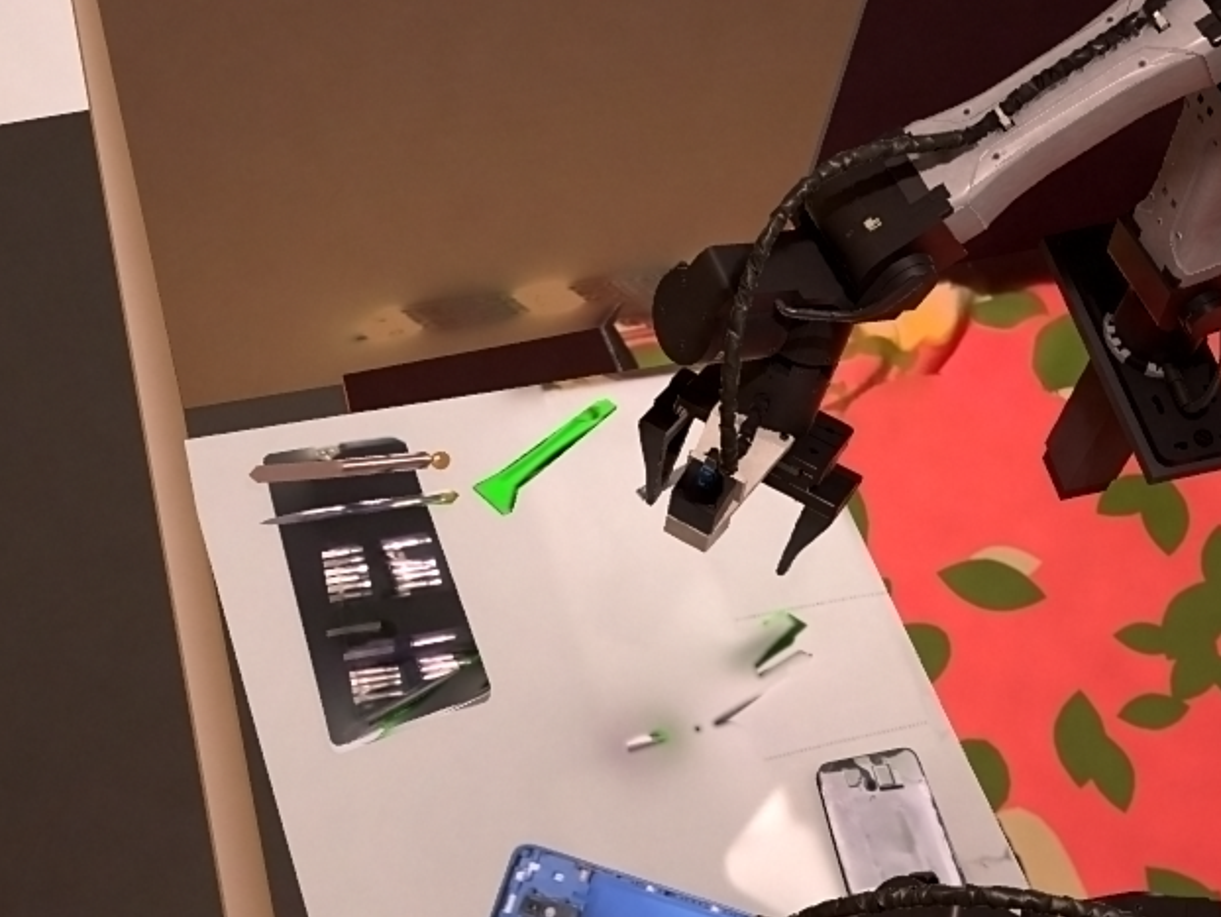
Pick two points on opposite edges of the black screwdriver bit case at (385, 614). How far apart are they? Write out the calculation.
True size ≈ 15.6 cm
Edges: (361, 514), (413, 728)
Size in pixels = √((413 - 361)² + (728 - 514)²) = 220 px
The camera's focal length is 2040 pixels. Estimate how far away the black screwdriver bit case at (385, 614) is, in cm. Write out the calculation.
Depth = focal length · true size / size in pixels = 2040 · 15.6 / 220 = 144.7 cm
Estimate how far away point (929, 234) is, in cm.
113.6
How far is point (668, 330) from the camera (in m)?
1.186
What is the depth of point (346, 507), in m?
1.407
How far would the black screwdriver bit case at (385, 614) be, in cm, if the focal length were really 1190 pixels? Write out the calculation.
Depth = focal length · true size / size in pixels = 1190 · 15.6 / 220 = 84.4 cm
